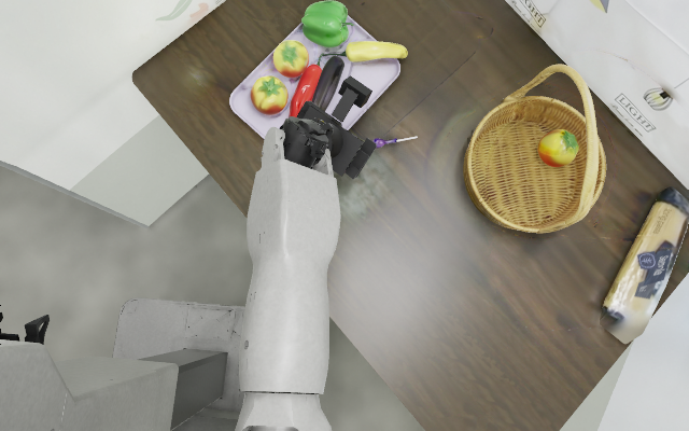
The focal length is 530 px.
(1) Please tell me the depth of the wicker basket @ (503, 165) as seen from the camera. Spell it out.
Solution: one thousand twenty-three millimetres
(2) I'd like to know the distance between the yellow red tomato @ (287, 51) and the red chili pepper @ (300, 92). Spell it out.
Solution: seventy-nine millimetres
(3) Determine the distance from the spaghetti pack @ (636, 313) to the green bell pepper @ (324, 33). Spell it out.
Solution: seven hundred seventy-six millimetres
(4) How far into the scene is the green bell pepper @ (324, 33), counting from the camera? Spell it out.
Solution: one thousand twenty-two millimetres
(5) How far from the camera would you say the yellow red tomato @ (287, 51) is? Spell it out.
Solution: one thousand eight millimetres
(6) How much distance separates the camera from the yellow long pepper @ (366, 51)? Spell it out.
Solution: one thousand thirty-five millimetres
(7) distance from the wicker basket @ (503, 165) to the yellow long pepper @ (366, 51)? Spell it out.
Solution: three hundred forty-five millimetres
